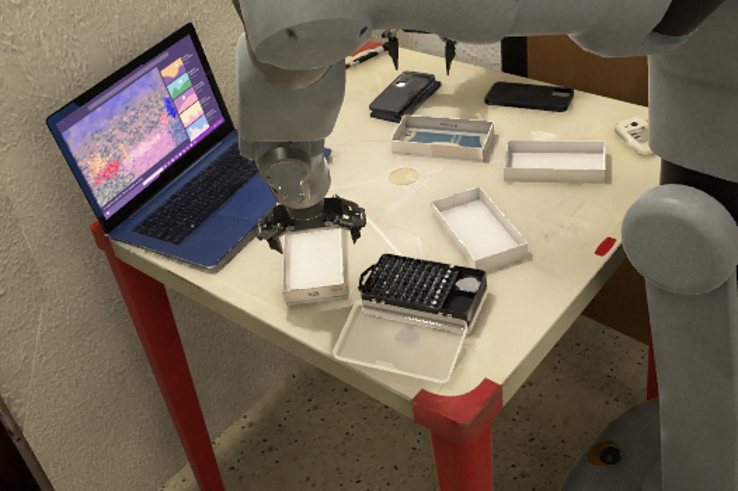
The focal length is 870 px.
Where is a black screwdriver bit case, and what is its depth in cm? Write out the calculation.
Position in the image: (414, 300)
Edge pixels: (355, 302), (471, 329)
Size in the image = √((471 − 355)² + (329 − 302)²) = 119 px
Physical size ≈ 16.5 cm
Depth = focal length × physical size ÷ size in the image = 870 × 16.5 ÷ 119 = 120.6 cm
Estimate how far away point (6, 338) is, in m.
1.52
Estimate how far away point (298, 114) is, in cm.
79.8
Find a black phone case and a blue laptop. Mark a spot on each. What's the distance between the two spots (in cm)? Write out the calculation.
Black phone case: pixel (532, 94), depth ≈ 161.9 cm
Blue laptop: pixel (177, 121), depth ≈ 152.4 cm
Difference in the image plane ≈ 64.1 cm
Depth difference = 161.9 − 152.4 = 9.5 cm
Total distance = √(difference in the image plane² + depth difference²) = √(64.1² + 9.5²) = 64.8 cm
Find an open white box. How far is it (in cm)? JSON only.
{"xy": [477, 239], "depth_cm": 132.2}
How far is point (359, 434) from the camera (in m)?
2.02
